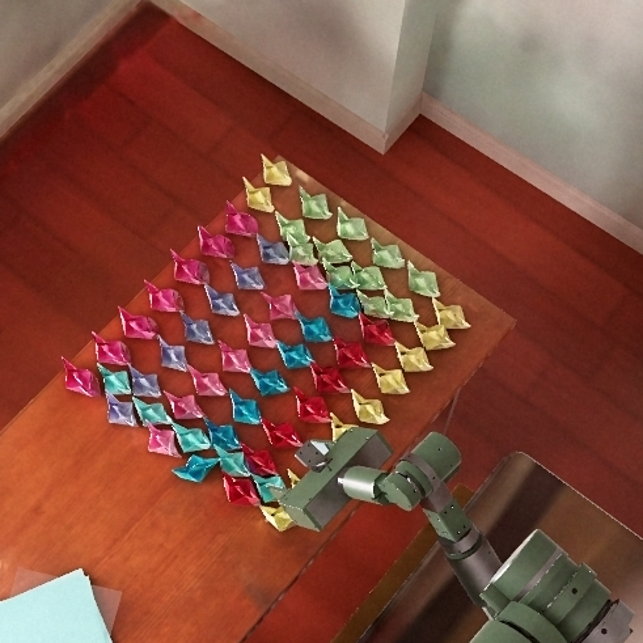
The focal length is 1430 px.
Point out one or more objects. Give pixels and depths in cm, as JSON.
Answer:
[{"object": "light teal paper sheet", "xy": [66, 639], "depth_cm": 201.2}]

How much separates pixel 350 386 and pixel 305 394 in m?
0.07

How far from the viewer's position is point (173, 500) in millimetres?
2120

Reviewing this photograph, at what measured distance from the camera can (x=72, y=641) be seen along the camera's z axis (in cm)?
201.1

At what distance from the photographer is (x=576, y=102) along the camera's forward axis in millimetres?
2980

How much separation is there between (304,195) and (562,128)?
93.1 cm

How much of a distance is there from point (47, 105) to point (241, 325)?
127.8 centimetres

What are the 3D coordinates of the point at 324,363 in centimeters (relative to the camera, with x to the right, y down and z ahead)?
(0.4, 6.6, 223.2)

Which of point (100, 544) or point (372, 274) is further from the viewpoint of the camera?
point (372, 274)

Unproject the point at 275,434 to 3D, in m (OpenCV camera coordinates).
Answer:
(-0.069, 0.170, 2.157)

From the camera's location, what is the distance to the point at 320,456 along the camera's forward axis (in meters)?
1.96

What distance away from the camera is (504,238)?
3212mm

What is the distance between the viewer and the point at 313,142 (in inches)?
130.03

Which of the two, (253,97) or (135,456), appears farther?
(253,97)

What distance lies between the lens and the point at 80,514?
2.10 metres

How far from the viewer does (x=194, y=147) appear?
3281 mm

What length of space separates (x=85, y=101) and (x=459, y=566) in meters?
1.84
